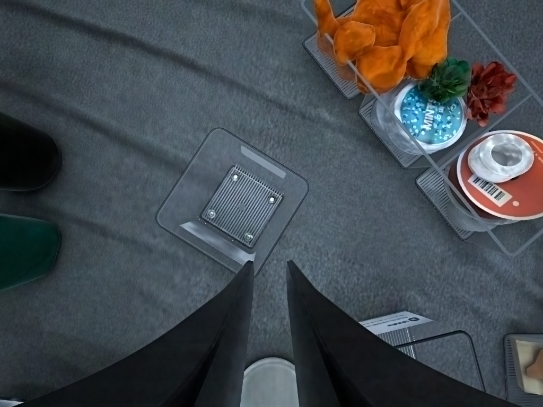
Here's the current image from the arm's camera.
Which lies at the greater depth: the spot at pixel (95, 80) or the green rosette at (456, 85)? the spot at pixel (95, 80)
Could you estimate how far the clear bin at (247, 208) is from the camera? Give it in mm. 284 mm
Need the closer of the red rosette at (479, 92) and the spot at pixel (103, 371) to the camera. the spot at pixel (103, 371)
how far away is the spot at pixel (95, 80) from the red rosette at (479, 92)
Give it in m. 0.434 m
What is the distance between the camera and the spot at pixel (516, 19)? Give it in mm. 312 mm
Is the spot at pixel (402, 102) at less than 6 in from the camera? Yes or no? no
